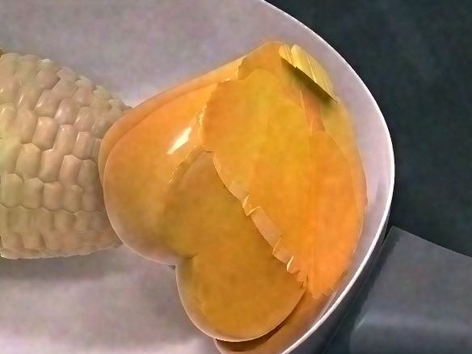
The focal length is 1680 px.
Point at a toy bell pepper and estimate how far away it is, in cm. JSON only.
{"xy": [239, 230], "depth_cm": 28.4}
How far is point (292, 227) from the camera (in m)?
0.29
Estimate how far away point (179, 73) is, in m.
0.36
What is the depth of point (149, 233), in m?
0.28
